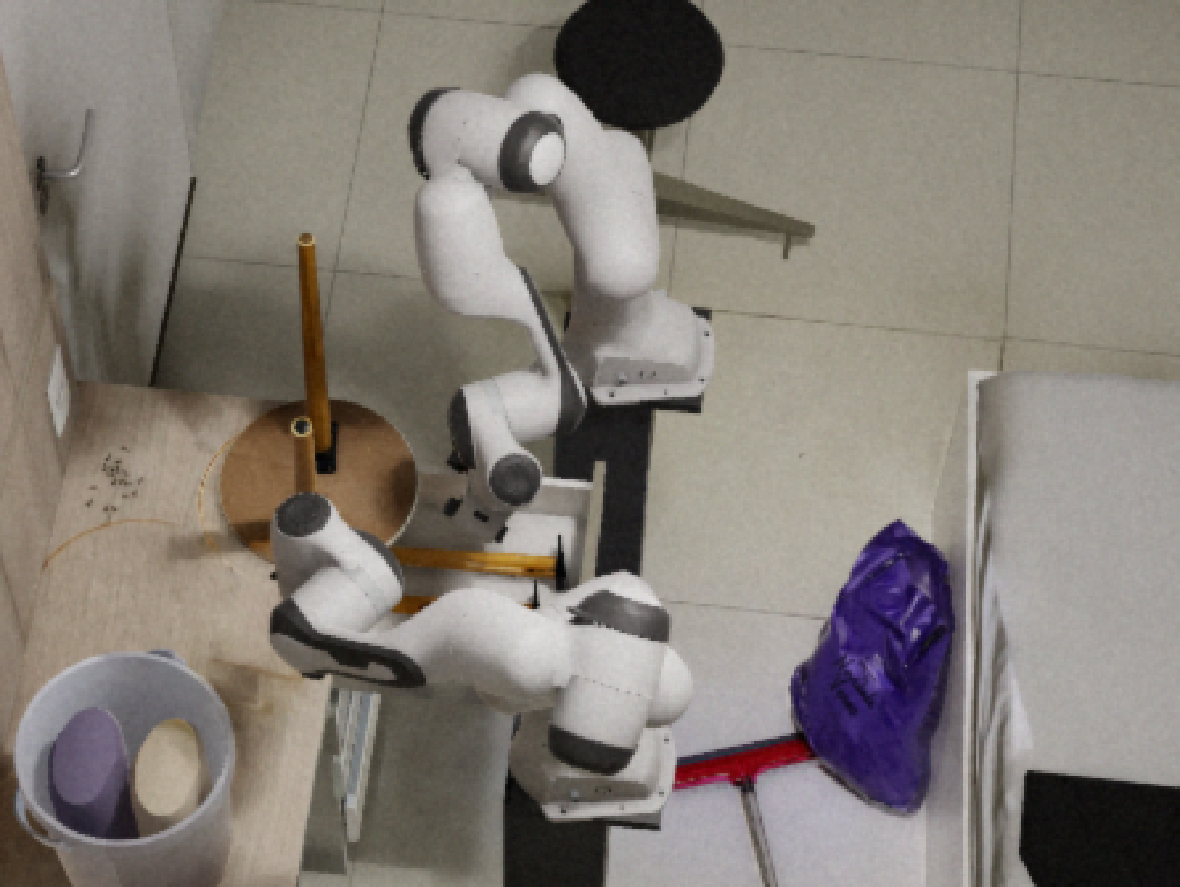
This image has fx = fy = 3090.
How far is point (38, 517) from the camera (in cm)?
423.6
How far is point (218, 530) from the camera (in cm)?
434.2
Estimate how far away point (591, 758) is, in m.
3.495
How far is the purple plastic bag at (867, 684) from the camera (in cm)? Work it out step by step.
Real size ≈ 43.2 cm
Endpoints: (850, 783), (898, 519)
Apparent size = sqrt((898 - 850)^2 + (783 - 519)^2) = 268 px
Depth = focal length * real size / apparent size = 3090 * 43.2 / 268 = 498.1 cm
